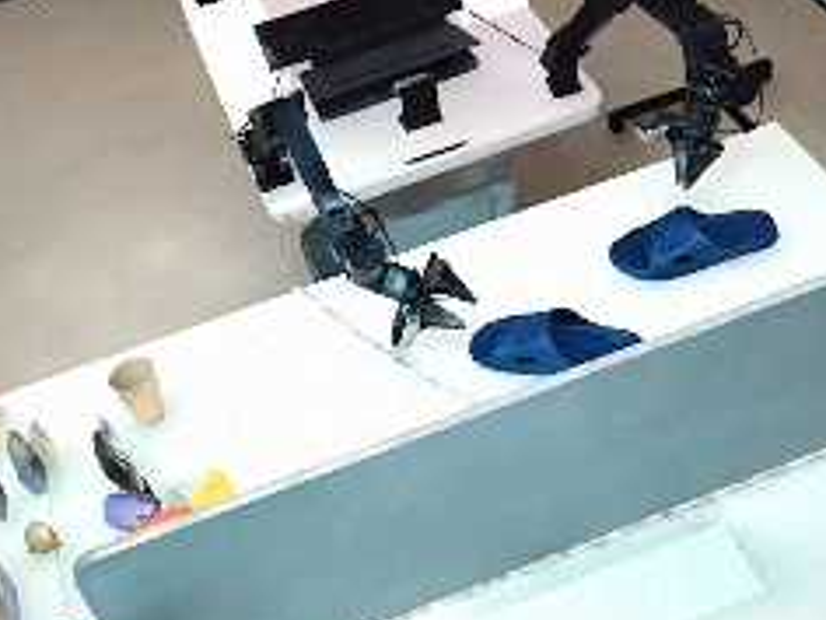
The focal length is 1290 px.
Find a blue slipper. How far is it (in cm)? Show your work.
Location: (680, 229)
Edge pixels: (612, 264), (766, 213)
Apparent span = sqrt((766 - 612)^2 + (264 - 213)^2) = 162 px
Real span ≈ 27.8 cm
Depth = focal length * real span / apparent span = 1290 * 27.8 / 162 = 221.4 cm
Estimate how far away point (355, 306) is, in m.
2.20
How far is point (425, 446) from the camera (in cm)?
153.3
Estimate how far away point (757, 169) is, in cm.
228.5
